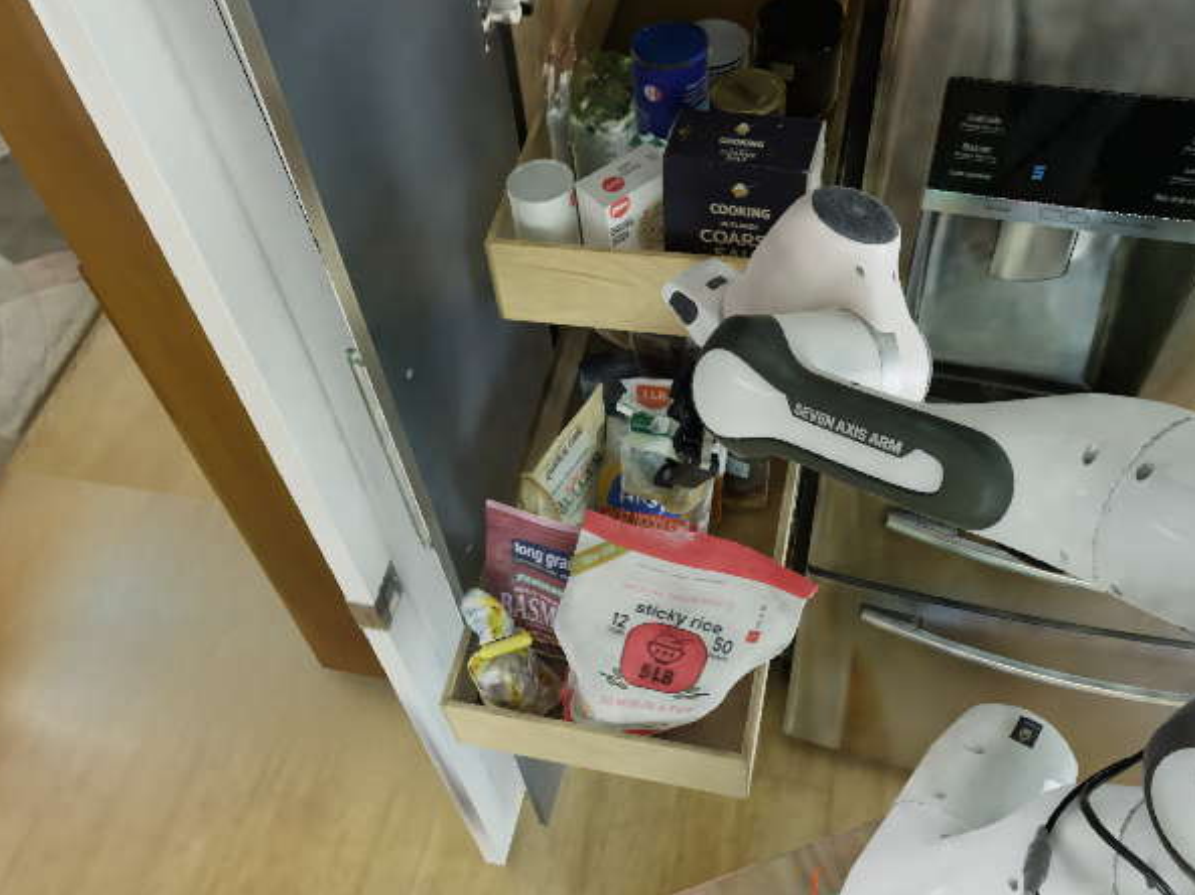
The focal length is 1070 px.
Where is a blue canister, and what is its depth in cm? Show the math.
Position in the image: (670, 83)
Opposite edges: (632, 80), (707, 80)
Size in pixels = 707 - 632 = 75 px
Actual size ≈ 7.2 cm
Distance from the camera = focal length × actual size / size in pixels = 1070 × 7.2 / 75 = 102.7 cm
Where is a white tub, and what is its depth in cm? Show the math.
Position in the image: (551, 182)
Opposite edges: (512, 207), (576, 200)
Size in pixels = √((576 - 512)² + (207 - 200)²) = 64 px
Actual size ≈ 6.4 cm
Distance from the camera = focal length × actual size / size in pixels = 1070 × 6.4 / 64 = 107.0 cm
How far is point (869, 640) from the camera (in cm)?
165.0
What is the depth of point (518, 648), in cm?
116.2
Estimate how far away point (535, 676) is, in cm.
116.5
